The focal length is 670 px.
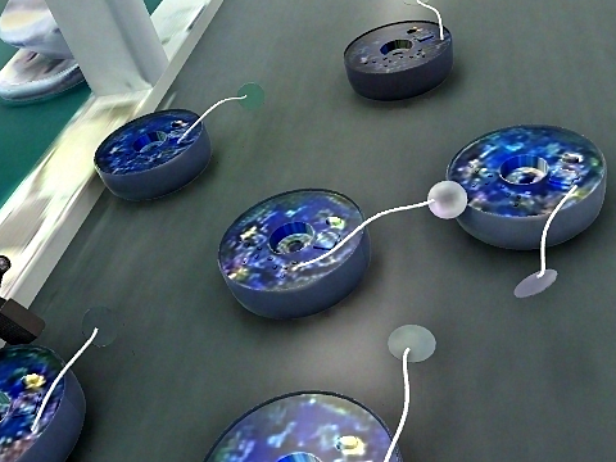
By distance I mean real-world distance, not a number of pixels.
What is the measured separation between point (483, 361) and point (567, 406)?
33 millimetres

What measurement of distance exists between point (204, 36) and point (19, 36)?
0.439 ft

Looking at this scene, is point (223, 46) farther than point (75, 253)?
Yes

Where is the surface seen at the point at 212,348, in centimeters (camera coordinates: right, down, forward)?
(-3.9, 4.8, 27.6)

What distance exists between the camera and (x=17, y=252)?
0.34 meters

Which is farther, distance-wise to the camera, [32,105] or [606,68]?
[32,105]

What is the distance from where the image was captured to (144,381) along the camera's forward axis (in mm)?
272

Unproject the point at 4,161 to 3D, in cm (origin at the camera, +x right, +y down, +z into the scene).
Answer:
(-19.2, -4.4, 43.1)

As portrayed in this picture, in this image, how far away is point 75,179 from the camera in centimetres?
38.6

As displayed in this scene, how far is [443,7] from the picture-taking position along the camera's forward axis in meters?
0.47

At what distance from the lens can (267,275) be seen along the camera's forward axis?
0.27 metres

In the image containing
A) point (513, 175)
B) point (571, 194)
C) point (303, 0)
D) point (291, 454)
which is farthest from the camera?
point (303, 0)

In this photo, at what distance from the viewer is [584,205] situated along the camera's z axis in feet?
0.84

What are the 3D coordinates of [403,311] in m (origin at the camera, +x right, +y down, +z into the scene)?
(0.038, 0.032, 0.264)

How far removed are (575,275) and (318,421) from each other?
117 mm

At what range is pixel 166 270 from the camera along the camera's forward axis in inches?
12.70

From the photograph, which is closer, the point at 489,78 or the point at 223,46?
the point at 489,78

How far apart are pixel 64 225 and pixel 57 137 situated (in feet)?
0.32

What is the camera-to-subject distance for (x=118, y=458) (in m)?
0.25

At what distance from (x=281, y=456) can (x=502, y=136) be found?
0.18 m

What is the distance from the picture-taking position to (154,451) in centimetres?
24.5

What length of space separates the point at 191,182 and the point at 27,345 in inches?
5.24

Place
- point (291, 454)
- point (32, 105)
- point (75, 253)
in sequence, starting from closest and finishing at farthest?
point (291, 454), point (75, 253), point (32, 105)
